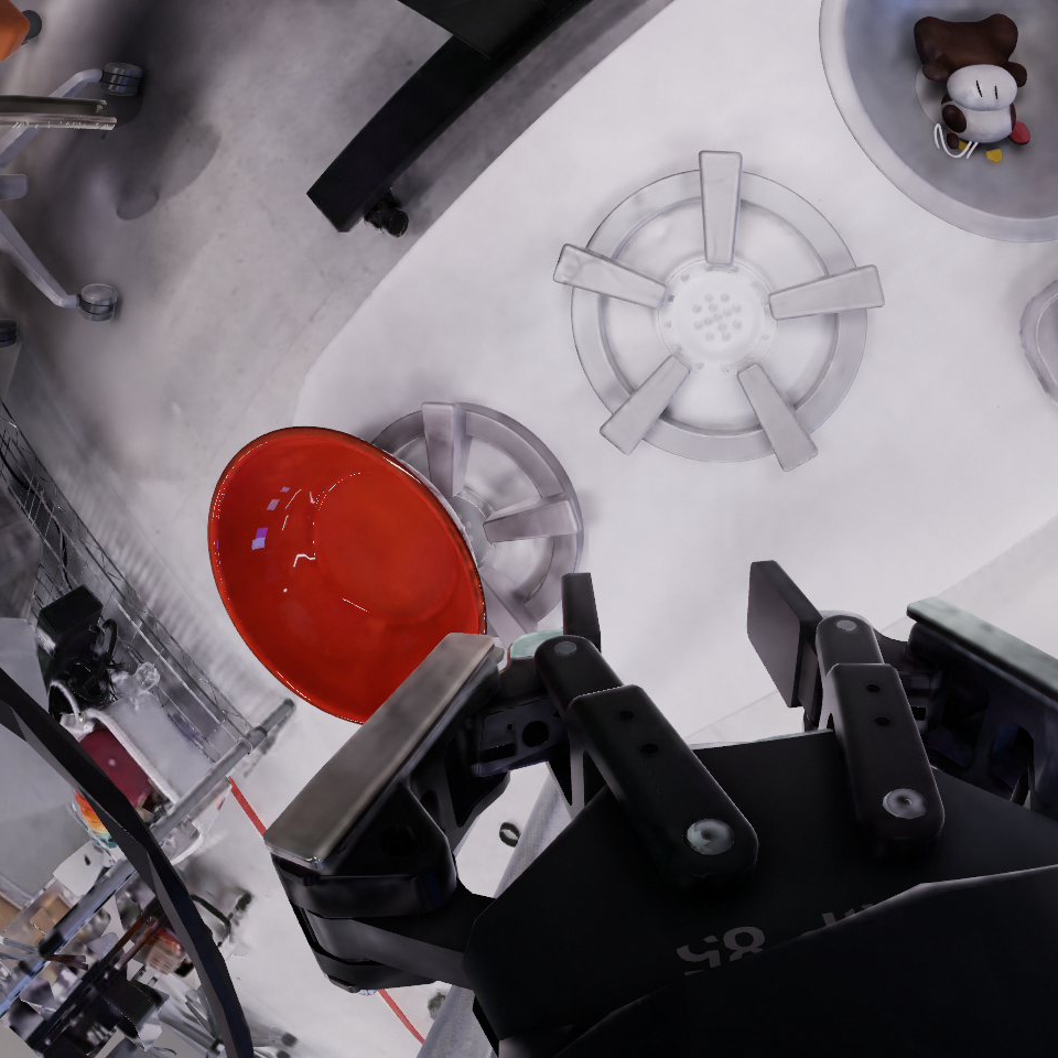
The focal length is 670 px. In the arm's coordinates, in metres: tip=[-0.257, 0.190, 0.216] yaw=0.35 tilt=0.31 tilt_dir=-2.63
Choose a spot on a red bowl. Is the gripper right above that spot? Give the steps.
Red bowl: pixel (335, 591)
Going straight down, the gripper lands at: (708, 453)
Gap right in the image ~ -0.200 m
Gap up in the image ~ -0.081 m
Image right, in the arm's axes = (cos(yaw), sin(yaw)) = (cos(0.35), sin(0.35)) = (0.939, 0.343)
Image up, in the arm's axes = (-sin(yaw), cos(yaw)) = (-0.343, 0.939)
Move = gap right * image right + gap up * image up = -0.200 * (0.939, 0.343) + (-0.081) * (-0.343, 0.939) = (-0.160, -0.145) m
Target = tip + move = (-0.257, 0.190) + (-0.160, -0.145) = (-0.417, 0.045) m
Distance to move = sqrt((-0.160)**2 + (-0.145)**2) = 0.216 m
Lined up (within 0.02 m)? 0.216 >= 0.02, so no
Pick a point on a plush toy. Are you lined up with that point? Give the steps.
Plush toy: pixel (990, 104)
Going straight down, the gripper lands at: (708, 453)
Gap right in the image ~ 0.140 m
Gap up in the image ~ 0.174 m
Image right, in the arm's axes = (cos(yaw), sin(yaw)) = (cos(0.35), sin(0.35)) = (0.939, 0.343)
Image up, in the arm's axes = (-sin(yaw), cos(yaw)) = (-0.343, 0.939)
Move = gap right * image right + gap up * image up = 0.140 * (0.939, 0.343) + 0.174 * (-0.343, 0.939) = (0.072, 0.211) m
Target = tip + move = (-0.257, 0.190) + (0.072, 0.211) = (-0.185, 0.401) m
Distance to move = sqrt(0.072**2 + 0.211**2) = 0.223 m
Lined up (within 0.02 m)? 0.223 >= 0.02, so no
